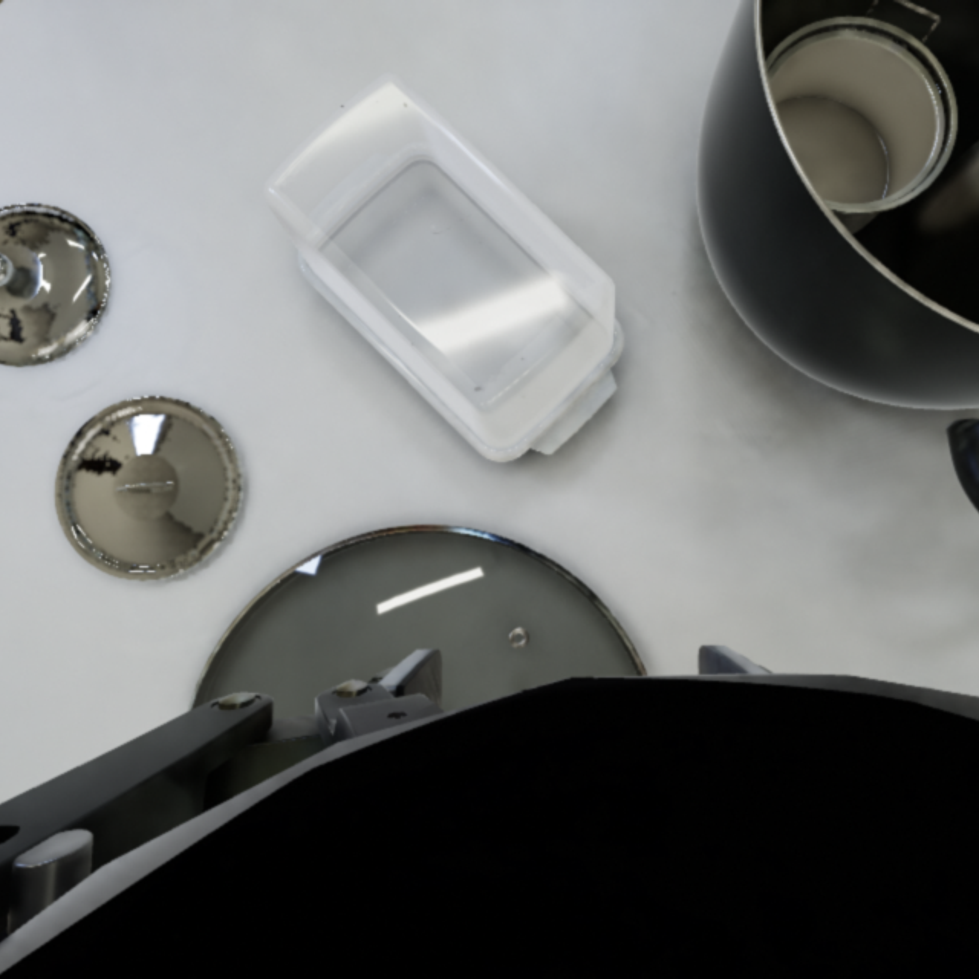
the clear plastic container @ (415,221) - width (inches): 3.5
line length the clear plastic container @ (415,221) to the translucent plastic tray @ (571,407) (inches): 4.2
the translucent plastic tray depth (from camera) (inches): 9.9
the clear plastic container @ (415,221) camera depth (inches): 7.7
